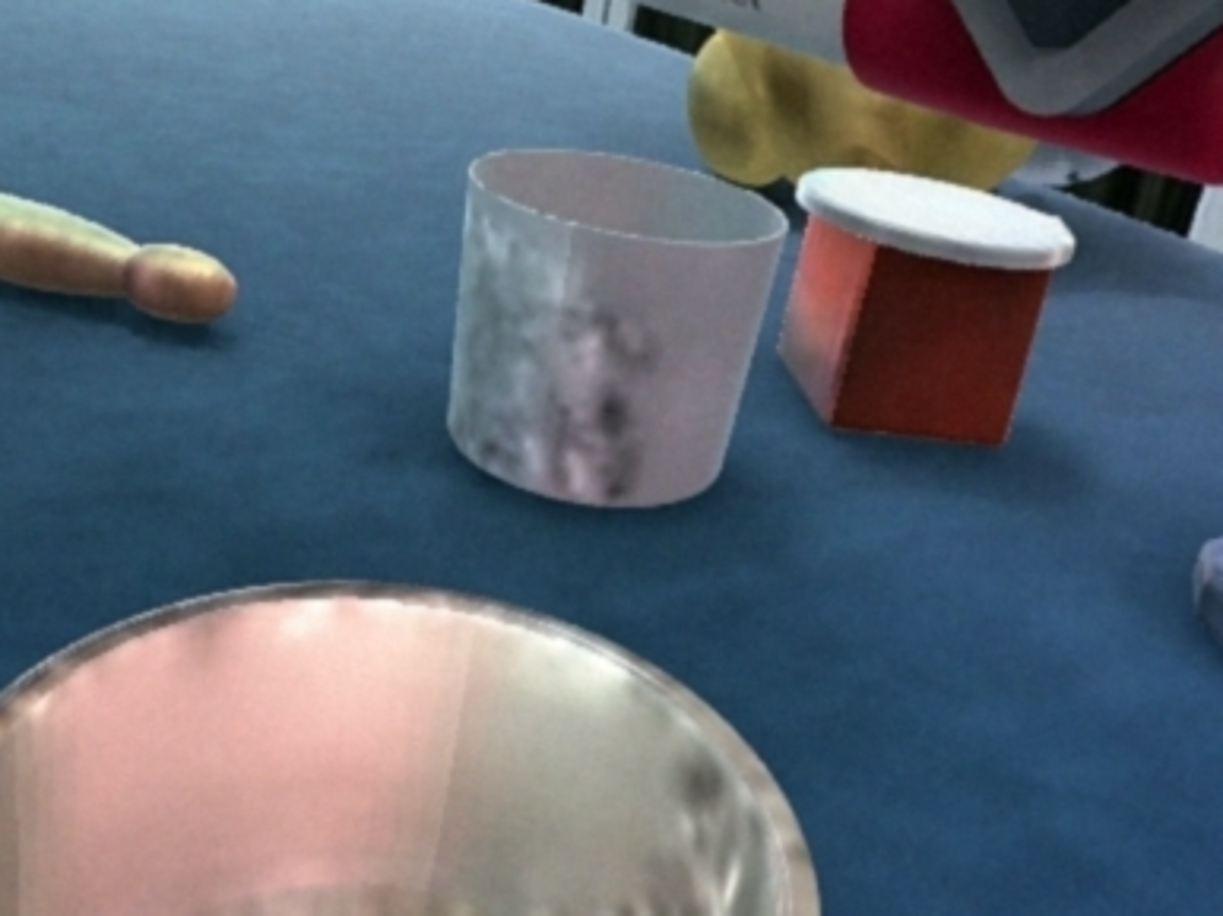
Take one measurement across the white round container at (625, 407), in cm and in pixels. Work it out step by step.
Physical size ≈ 4.8 cm
Edge pixels: (456, 305), (750, 354)
Size in pixels = √((750 - 456)² + (354 - 305)²) = 298 px
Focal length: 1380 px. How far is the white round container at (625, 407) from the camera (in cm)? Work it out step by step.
Distance from the camera = focal length · physical size / size in pixels = 1380 · 4.8 / 298 = 22.2 cm
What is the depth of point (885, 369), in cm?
26.6
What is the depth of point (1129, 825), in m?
0.168
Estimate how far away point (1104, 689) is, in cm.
19.7
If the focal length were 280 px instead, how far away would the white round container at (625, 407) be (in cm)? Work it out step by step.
Distance from the camera = focal length · physical size / size in pixels = 280 · 4.8 / 298 = 4.5 cm
